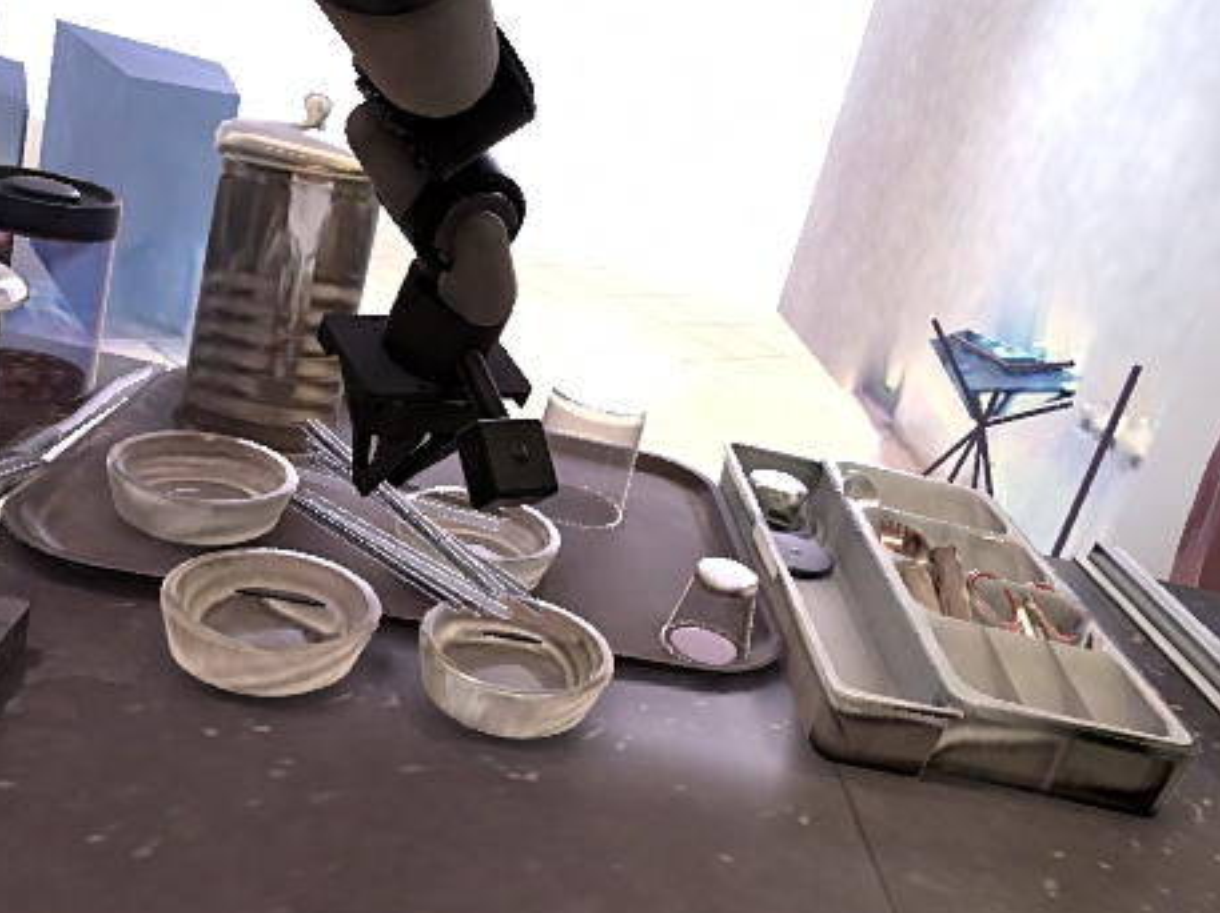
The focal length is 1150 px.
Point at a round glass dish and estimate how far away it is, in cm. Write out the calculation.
Pixel: (476, 666)
Edges: (422, 676), (613, 657)
Apparent size = √((613 - 422)² + (676 - 657)²) = 192 px
Actual size ≈ 10.1 cm
Depth = focal length · actual size / apparent size = 1150 · 10.1 / 192 = 60.5 cm
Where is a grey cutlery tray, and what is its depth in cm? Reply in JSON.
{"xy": [965, 698], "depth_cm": 66.5}
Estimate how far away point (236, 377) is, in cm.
78.1
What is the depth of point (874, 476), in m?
1.028
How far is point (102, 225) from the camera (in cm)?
76.8
